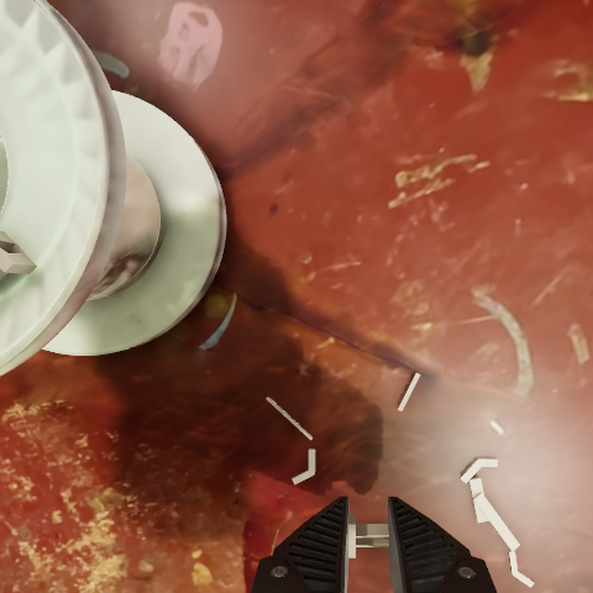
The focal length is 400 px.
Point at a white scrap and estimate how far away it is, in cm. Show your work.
Pixel: (483, 507)
Edge pixels: (476, 494), (516, 548)
Apparent span = sqrt((516 - 476)^2 + (548 - 494)^2) = 67 px
Physical span ≈ 3.6 cm
Depth = focal length * physical span / apparent span = 400 * 3.6 / 67 = 21.5 cm
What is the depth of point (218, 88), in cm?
20.8
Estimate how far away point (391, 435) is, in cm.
20.8
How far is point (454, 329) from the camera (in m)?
0.208
